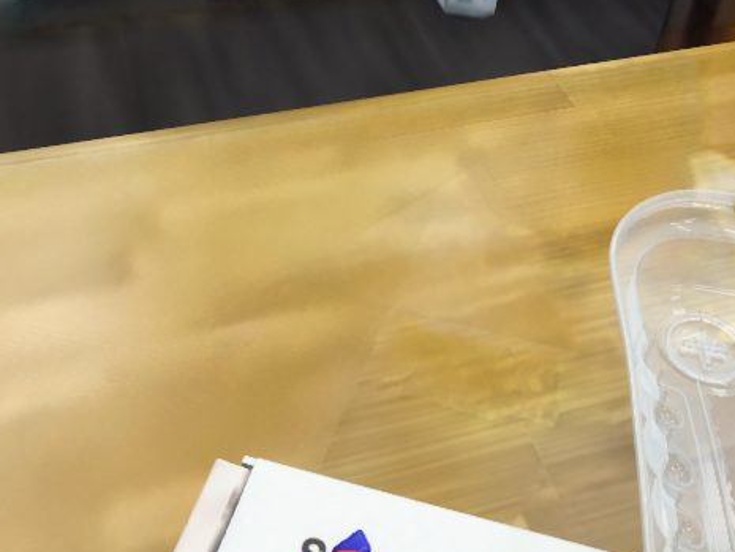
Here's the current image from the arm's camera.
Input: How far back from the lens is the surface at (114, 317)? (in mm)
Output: Roughly 442 millimetres.
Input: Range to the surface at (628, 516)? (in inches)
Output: Roughly 15.1 inches.
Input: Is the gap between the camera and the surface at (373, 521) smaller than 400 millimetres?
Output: Yes.
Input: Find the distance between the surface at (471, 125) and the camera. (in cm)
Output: Roughly 55.5 centimetres.
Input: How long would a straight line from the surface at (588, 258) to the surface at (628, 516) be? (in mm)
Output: Roughly 150 millimetres.
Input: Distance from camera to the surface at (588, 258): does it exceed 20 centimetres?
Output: Yes.
